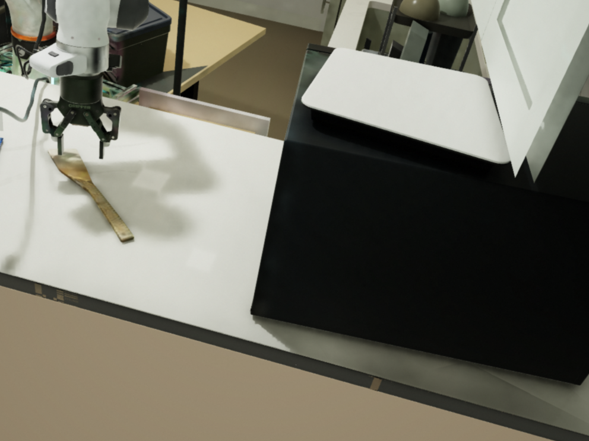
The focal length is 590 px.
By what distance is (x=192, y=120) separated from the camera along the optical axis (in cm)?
141.2

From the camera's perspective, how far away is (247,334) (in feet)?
2.988

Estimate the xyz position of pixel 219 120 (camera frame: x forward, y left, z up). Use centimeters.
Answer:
(162.0, 20.8, 27.7)

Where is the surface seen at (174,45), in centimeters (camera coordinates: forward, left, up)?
(223.0, 46.0, 67.4)

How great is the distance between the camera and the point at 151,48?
6.249 feet

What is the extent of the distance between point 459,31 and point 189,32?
1.192 meters

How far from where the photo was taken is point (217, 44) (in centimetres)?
230.4

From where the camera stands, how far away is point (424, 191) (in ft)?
2.519

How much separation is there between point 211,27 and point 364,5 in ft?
2.123

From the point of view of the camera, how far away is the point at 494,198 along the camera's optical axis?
0.763 metres

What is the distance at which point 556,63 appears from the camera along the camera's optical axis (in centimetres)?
63.2

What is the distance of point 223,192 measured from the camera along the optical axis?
1198 mm

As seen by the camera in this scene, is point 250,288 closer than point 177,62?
Yes

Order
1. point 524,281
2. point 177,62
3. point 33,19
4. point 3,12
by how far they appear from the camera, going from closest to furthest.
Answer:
point 524,281 → point 33,19 → point 177,62 → point 3,12

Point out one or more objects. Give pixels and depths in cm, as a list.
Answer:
- white tray (374, 85): 85.8 cm
- pale green bowl (449, 0): 167.3 cm
- dish rack (466, 24): 164.4 cm
- wooden spatula (78, 172): 114.8 cm

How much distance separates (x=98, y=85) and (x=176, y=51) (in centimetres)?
82.7

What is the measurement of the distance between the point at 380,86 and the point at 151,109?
73.9 cm

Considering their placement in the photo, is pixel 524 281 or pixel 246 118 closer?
pixel 524 281
